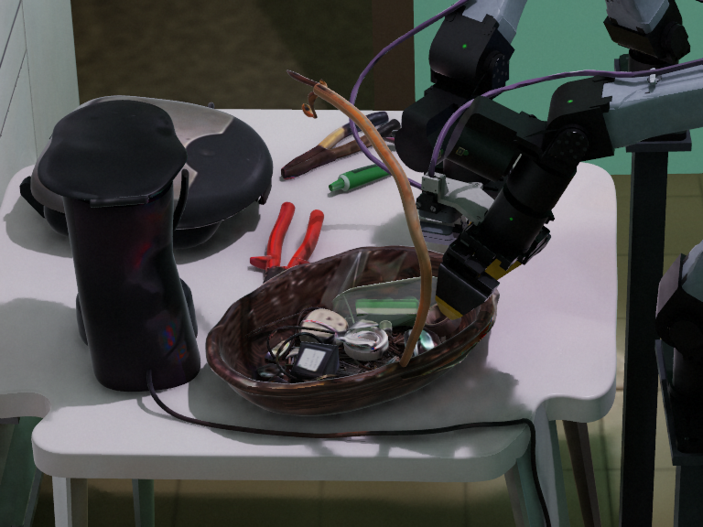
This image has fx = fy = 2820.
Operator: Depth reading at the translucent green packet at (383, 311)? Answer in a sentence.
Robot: Relative to the camera, the translucent green packet at (383, 311) sits at a depth of 3.11 metres.
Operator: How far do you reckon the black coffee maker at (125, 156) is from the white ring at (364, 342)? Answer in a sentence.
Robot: The vector from the black coffee maker at (125, 156) to the white ring at (364, 342) has a length of 0.34 metres.
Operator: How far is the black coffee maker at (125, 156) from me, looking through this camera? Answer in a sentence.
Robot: The black coffee maker at (125, 156) sits 2.97 metres from the camera.
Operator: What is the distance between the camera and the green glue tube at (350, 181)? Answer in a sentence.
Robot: The green glue tube at (350, 181) has a depth from the camera of 3.39 metres.
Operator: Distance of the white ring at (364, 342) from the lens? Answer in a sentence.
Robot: In camera coordinates, the white ring at (364, 342) has a depth of 3.07 metres.
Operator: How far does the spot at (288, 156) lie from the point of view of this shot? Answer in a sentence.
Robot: The camera's distance to the spot at (288, 156) comes out to 3.47 metres.
